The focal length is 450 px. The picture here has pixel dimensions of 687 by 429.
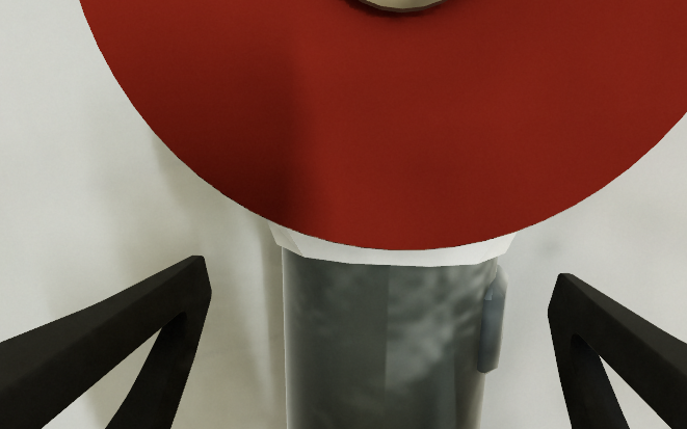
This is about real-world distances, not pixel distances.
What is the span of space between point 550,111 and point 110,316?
0.265 feet

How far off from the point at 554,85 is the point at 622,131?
12 mm

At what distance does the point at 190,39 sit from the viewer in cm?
6.7

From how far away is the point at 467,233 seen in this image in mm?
71

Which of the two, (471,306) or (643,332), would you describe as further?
(471,306)

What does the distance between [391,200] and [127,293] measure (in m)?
0.058

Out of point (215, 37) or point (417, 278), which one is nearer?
point (215, 37)

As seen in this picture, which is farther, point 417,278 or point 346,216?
point 417,278

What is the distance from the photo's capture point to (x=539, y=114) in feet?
0.213

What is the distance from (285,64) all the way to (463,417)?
100mm

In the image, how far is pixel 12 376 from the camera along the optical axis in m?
0.064

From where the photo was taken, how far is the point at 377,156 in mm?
69

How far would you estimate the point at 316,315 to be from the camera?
0.112 meters

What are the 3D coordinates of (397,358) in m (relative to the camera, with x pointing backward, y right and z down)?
(-0.107, 0.013, 0.034)

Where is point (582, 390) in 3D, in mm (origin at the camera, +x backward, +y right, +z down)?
(-98, 52, 38)

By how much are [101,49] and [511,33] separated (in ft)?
0.200

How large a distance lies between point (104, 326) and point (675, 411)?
0.093 m

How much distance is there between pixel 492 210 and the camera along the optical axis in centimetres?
6.9

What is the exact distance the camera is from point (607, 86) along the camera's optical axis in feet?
0.207

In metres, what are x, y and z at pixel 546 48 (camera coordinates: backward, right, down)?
(-0.063, 0.029, -0.024)

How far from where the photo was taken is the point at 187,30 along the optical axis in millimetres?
67
